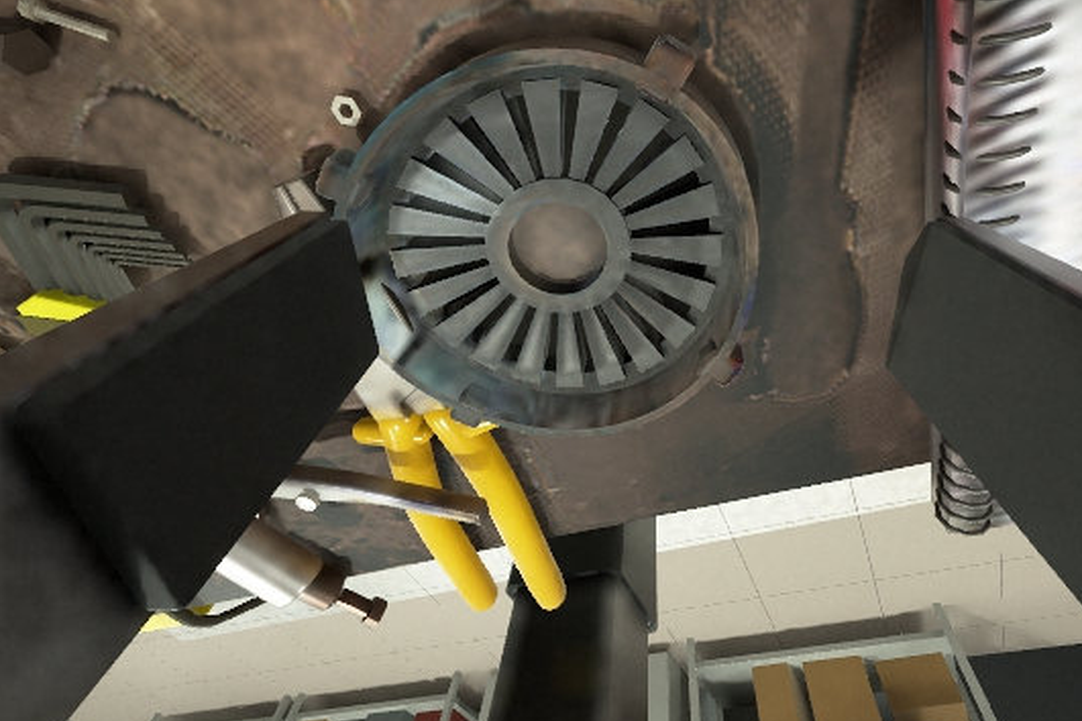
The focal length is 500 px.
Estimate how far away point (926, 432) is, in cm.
17.9
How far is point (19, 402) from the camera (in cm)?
3.4
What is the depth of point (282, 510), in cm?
22.4
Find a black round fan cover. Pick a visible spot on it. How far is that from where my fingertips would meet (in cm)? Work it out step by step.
Where the fingertips would meet: at (632, 292), depth ≈ 7.5 cm
Black round fan cover: at (693, 259), depth ≈ 13.9 cm
Forward = object depth − fingertip depth = 13.9 − 7.5 = 6.4 cm
Right of the fingertips ≈ 1.9 cm
Down from the fingertips ≈ -0.9 cm
Total distance = √(forward² + right² + down²) = √(6.4² + 1.9² + (-0.9)²) = 6.7 cm
